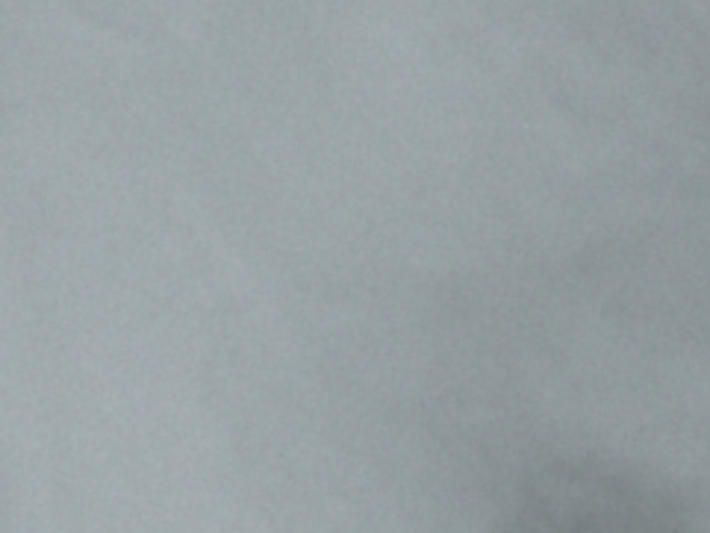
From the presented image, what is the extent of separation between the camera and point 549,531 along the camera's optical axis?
14.2 centimetres

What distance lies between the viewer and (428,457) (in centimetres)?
13.9

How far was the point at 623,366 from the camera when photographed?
0.135 m

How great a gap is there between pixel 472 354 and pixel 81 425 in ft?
0.072

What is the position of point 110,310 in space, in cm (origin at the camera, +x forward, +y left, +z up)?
(13.5, 1.3, -0.2)

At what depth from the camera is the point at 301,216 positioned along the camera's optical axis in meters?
0.133

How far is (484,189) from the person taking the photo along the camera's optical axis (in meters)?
0.132

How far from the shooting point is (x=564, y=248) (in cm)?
13.3

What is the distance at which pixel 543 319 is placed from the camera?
13.4cm

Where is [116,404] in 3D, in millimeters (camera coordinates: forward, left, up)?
(137, 13, -8)

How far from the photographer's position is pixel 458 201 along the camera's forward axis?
0.133 m

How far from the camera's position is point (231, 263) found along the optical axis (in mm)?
133

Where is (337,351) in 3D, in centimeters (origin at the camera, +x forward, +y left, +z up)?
(13.6, 0.1, -0.5)
